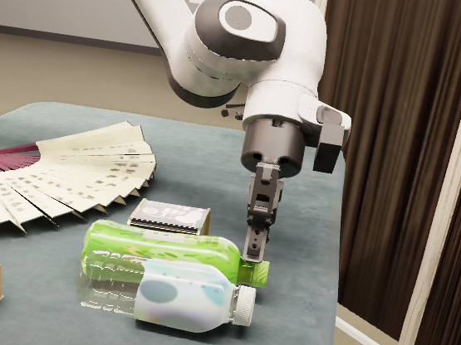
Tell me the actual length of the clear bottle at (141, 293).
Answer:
16.3 cm.
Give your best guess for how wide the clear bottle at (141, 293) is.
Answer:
6.5 cm.
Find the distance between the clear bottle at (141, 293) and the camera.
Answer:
63.4 cm.
